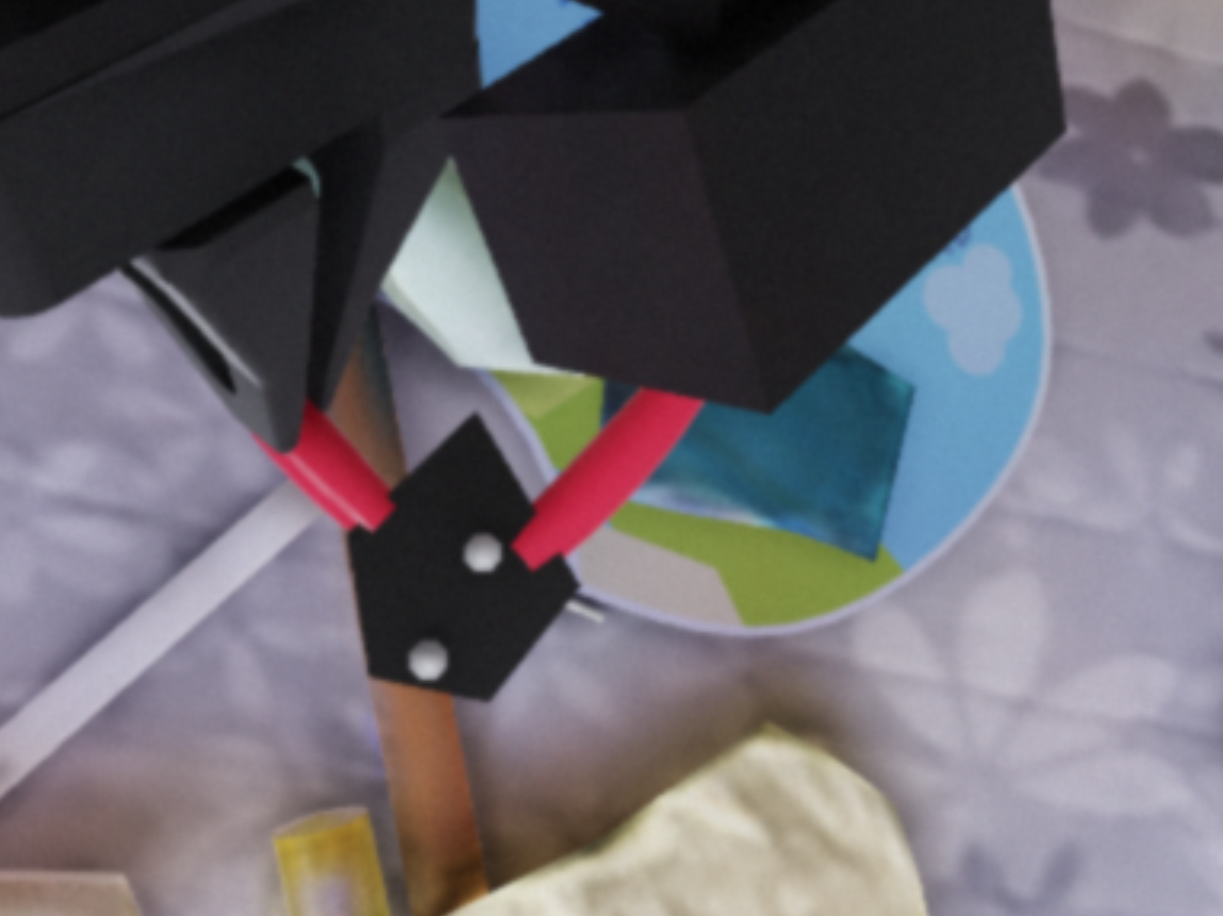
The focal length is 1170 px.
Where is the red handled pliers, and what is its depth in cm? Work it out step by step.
Location: (439, 617)
Opposite edges: (475, 412), (484, 702)
Apparent size = sqrt((484 - 475)**2 + (702 - 412)**2) = 290 px
Real size ~ 5.0 cm
Distance from the camera = focal length * real size / apparent size = 1170 * 5.0 / 290 = 20.2 cm
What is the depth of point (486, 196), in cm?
8.7
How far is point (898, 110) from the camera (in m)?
0.081
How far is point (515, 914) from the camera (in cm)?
24.1
